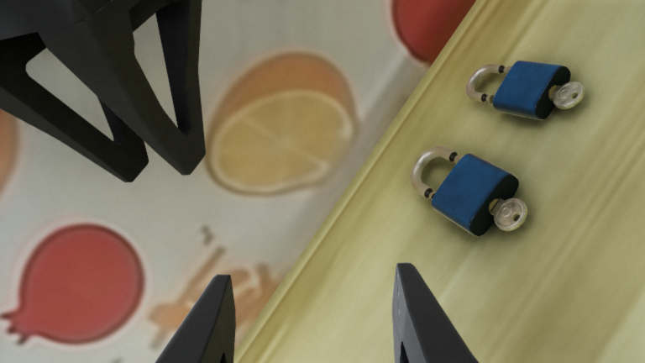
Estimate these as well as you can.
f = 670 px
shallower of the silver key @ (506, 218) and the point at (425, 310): the point at (425, 310)
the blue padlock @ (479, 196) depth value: 31.9 centimetres
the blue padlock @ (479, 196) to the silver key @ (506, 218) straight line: 1.7 centimetres
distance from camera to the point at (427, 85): 41.7 centimetres
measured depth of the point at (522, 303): 29.0 centimetres
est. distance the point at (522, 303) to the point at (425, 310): 19.3 centimetres
